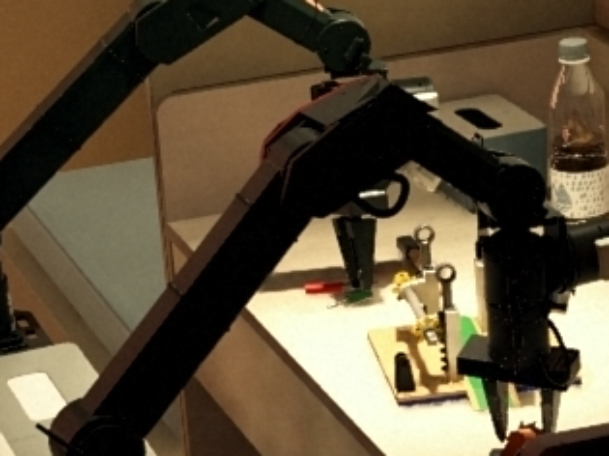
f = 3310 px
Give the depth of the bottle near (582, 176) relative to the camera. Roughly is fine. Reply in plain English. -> About 3.6 m from the camera.
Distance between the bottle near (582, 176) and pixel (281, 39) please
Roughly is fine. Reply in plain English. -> It's about 0.4 m.
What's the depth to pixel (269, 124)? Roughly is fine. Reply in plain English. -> Somewhere near 3.8 m.
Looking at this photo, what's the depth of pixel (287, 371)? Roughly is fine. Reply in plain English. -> Depth: 3.4 m.
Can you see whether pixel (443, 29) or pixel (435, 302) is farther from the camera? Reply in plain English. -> It would be pixel (443, 29).
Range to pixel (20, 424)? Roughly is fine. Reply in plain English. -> Around 3.2 m.
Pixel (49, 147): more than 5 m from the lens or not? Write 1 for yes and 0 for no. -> 0
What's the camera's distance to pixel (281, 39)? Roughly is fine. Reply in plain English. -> Depth: 3.8 m.
